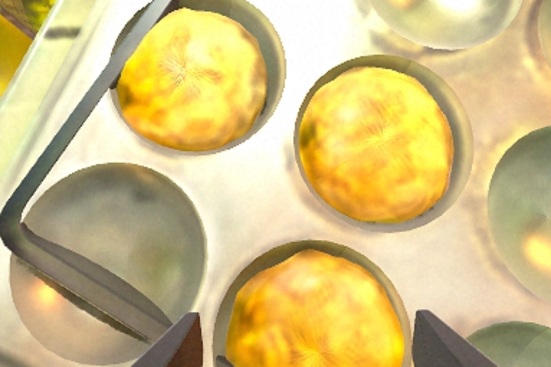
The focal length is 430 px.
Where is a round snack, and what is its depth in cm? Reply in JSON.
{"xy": [315, 295], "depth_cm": 14.0}
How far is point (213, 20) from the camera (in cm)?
16.1
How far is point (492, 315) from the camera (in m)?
0.143
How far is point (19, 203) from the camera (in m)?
0.145
